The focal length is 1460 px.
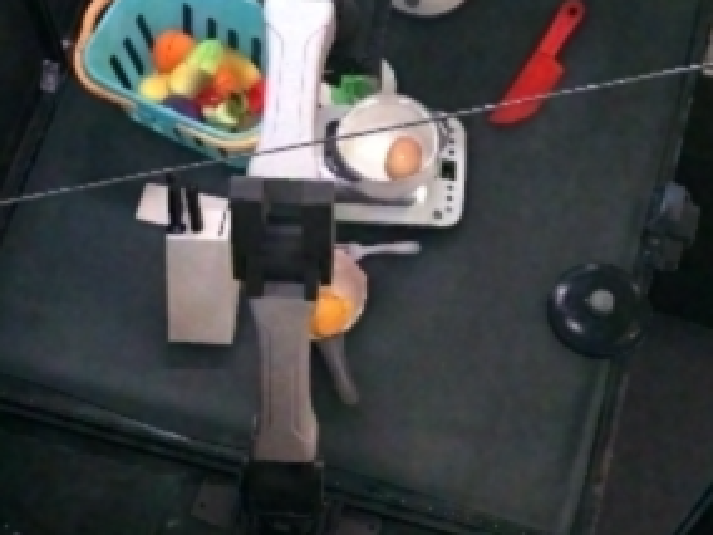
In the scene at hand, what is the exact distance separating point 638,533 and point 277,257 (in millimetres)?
1226

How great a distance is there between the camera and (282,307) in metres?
1.346

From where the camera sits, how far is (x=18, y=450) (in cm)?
160.7

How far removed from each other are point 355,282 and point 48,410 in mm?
377

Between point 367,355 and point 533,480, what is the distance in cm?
23.2

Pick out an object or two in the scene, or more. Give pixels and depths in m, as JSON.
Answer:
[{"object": "red knife", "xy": [541, 79], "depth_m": 1.807}, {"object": "teal basket", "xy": [161, 3], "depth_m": 1.768}]

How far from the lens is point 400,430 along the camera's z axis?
1.617m

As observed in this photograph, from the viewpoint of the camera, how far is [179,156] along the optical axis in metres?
1.767

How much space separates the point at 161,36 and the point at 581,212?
0.545 m

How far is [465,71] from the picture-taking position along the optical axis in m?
1.817

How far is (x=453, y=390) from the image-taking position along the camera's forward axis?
5.371 ft

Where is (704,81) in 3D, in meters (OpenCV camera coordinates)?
(0.490, -0.261, 2.110)

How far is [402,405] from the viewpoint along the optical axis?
162.9cm

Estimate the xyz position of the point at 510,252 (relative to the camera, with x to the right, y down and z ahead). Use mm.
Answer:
(179, -17, 1711)

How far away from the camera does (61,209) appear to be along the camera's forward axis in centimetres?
173.6
